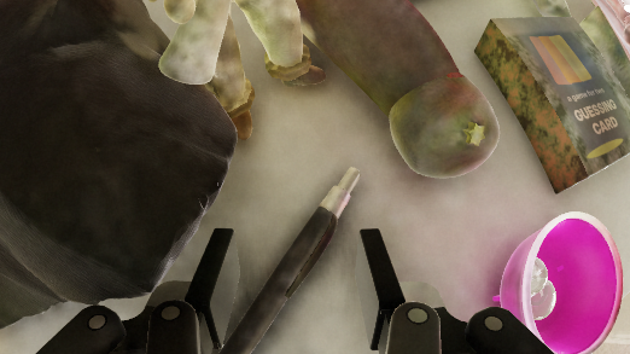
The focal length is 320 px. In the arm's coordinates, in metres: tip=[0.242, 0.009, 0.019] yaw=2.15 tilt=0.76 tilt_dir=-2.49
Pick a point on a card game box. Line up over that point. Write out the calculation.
Card game box: at (579, 85)
Where the gripper would land: (298, 253)
Gap right in the picture ≈ 0.154 m
Gap up in the picture ≈ 0.074 m
Picture right, in the arm's axes = (cos(yaw), sin(yaw)) = (cos(2.15), sin(2.15)) = (-0.547, 0.837)
Picture up, in the arm's axes = (-sin(yaw), cos(yaw)) = (-0.837, -0.547)
Move = gap right × picture right + gap up × picture up = 0.154 × (-0.547, 0.837) + 0.074 × (-0.837, -0.547) = (-0.146, 0.088) m
New position = tip + move = (0.242, 0.009) + (-0.146, 0.088) = (0.096, 0.097) m
Length of the move = √((-0.146)² + 0.088²) = 0.170 m
Already lined up (within 0.02 m)? 0.170 ≥ 0.02, so no
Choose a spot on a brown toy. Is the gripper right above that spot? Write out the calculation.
Brown toy: at (453, 117)
Where the gripper would land: (298, 253)
Gap right in the picture ≈ 0.057 m
Gap up in the picture ≈ 0.042 m
Picture right, in the arm's axes = (cos(yaw), sin(yaw)) = (cos(2.15), sin(2.15)) = (-0.547, 0.837)
Picture up, in the arm's axes = (-sin(yaw), cos(yaw)) = (-0.837, -0.547)
Move = gap right × picture right + gap up × picture up = 0.057 × (-0.547, 0.837) + 0.042 × (-0.837, -0.547) = (-0.066, 0.025) m
New position = tip + move = (0.242, 0.009) + (-0.066, 0.025) = (0.176, 0.034) m
Length of the move = √((-0.066)² + 0.025²) = 0.071 m
Lined up (within 0.02 m)? 0.071 ≥ 0.02, so no
